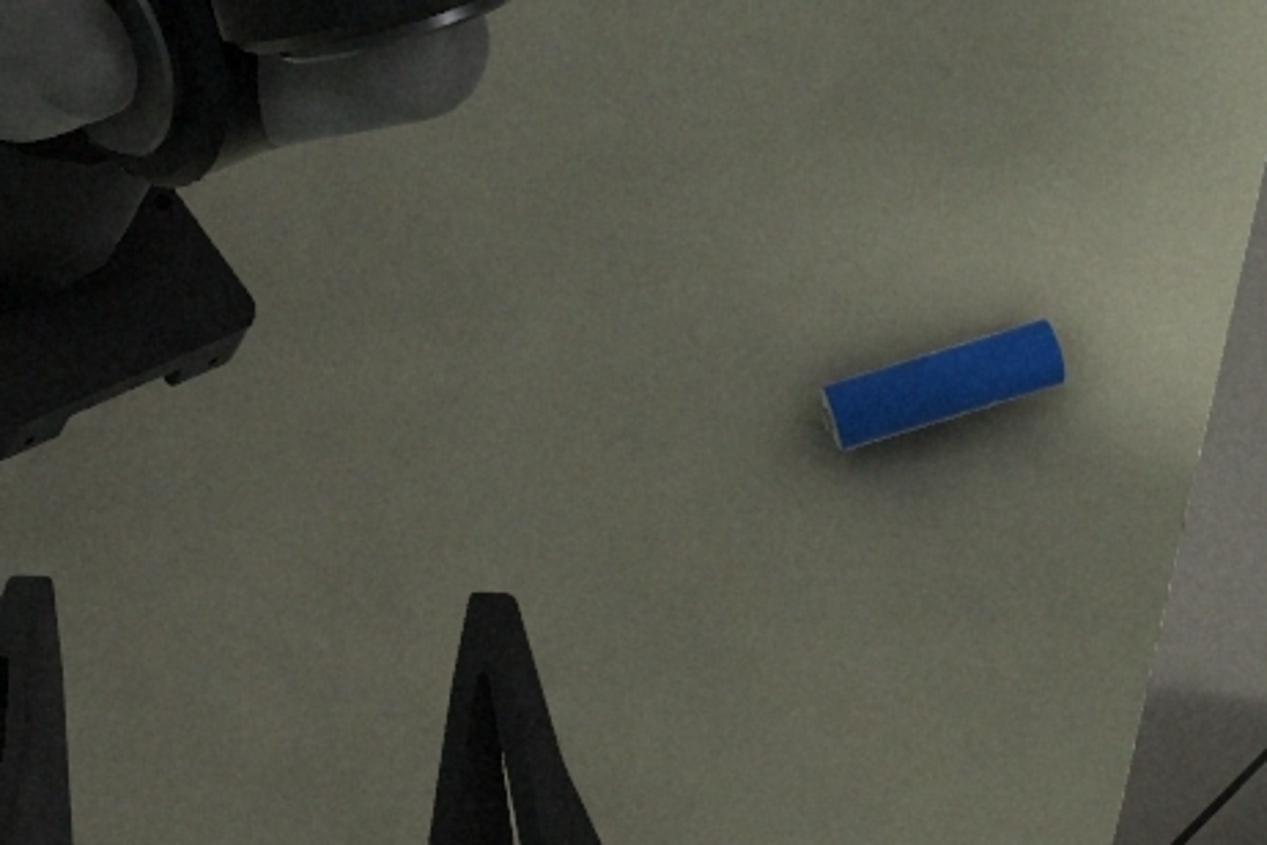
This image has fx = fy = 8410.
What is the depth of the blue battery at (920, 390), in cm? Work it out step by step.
Physical span ~ 5.1 cm
Edges: (822, 421), (1060, 348)
Span in pixels = sqrt((1060 - 822)**2 + (421 - 348)**2) = 249 px
Depth = focal length * physical span / span in pixels = 8410 * 5.1 / 249 = 172.3 cm
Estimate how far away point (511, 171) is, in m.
1.746
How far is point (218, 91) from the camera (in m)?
1.511
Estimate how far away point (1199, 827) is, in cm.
248.4
